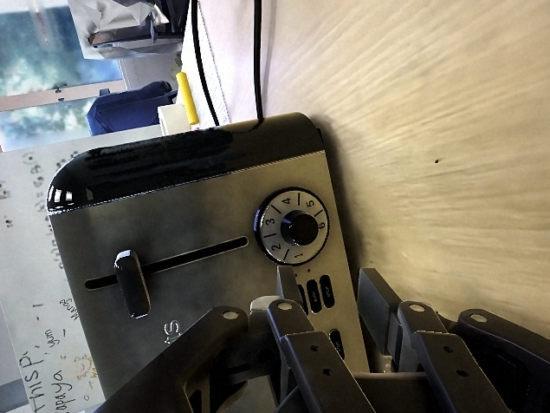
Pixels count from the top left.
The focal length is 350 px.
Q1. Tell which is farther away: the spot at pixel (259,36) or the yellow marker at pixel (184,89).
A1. The yellow marker at pixel (184,89) is further.

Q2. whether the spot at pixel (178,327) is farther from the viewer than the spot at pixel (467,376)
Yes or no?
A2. yes

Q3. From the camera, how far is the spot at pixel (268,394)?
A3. 230 millimeters or so.

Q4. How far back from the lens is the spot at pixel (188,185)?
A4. 206 millimeters, roughly.

